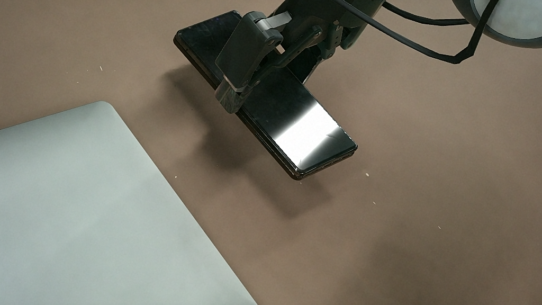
Input: Does the gap between the lens and the black phone seen at [272, 99] exceed 0.5 m?
A. Yes B. No
Output: A
Input: How far from the camera would you say the spot at pixel [139, 153] is?
A. 0.6 m B. 1.2 m
Output: B
Input: How far does the spot at pixel [150, 223] sit from the spot at pixel [512, 257]?
A. 0.3 m B. 0.5 m C. 0.8 m
Output: A
Input: Let me know the depth of the spot at pixel [150, 223].
A. 3.8 m B. 1.2 m C. 2.1 m D. 0.6 m
Output: B
